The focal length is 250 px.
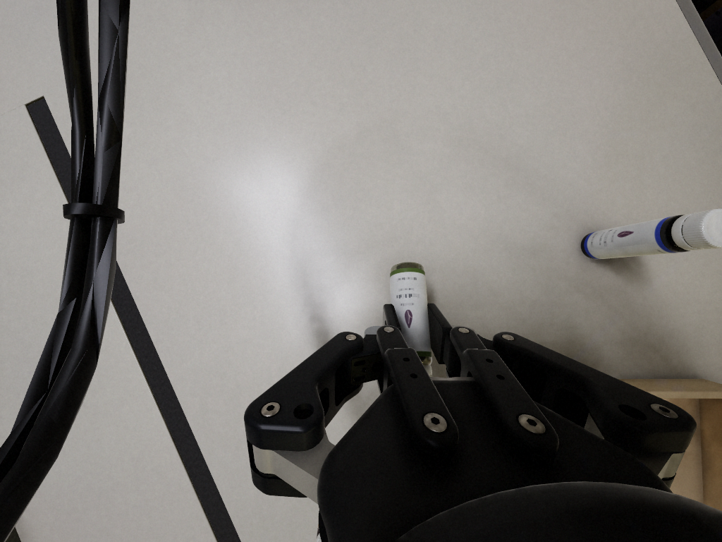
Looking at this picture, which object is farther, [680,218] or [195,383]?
[195,383]

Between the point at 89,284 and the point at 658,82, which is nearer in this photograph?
the point at 89,284

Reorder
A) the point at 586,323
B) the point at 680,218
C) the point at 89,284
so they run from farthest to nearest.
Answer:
the point at 586,323 > the point at 680,218 > the point at 89,284

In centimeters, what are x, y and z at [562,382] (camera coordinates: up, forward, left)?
(-4.2, 9.3, -7.6)

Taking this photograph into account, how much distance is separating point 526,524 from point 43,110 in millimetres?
411

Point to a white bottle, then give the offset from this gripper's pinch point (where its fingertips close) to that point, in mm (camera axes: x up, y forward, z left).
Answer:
(637, 238), offset (53, 5, -161)

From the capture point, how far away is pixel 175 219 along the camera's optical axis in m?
0.222

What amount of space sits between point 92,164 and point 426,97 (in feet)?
0.784

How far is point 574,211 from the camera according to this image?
0.218 meters

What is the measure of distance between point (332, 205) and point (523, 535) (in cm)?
21.6

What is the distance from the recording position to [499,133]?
221mm

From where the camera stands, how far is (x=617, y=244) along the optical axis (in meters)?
0.185

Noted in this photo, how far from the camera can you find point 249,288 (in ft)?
0.719

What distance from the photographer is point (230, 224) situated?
221 mm

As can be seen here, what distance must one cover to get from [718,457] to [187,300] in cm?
46.0

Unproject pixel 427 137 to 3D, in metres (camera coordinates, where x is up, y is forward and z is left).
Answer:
(0.120, 0.222, -0.060)

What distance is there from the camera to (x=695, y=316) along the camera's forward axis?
0.215 meters

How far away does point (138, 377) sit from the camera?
0.218 m
